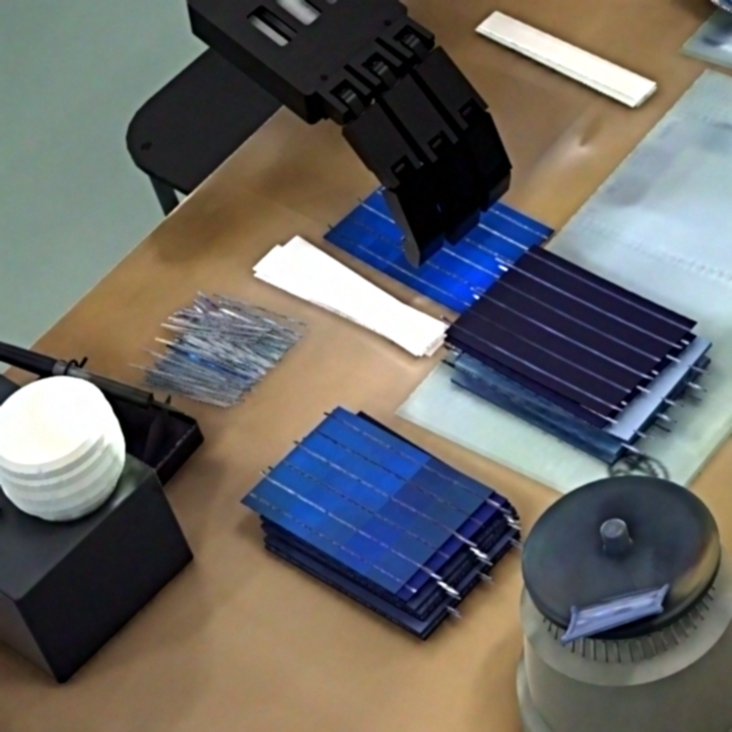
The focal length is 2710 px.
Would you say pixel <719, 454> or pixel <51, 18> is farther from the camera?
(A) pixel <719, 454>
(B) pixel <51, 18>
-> B
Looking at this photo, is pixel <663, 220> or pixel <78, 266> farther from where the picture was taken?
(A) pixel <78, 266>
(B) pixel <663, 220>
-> A
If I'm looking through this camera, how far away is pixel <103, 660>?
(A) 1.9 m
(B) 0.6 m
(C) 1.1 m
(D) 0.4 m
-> A
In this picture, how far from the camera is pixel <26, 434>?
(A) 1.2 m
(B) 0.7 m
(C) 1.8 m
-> C
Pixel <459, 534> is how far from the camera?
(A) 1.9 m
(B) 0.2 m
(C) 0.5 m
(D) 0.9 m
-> A
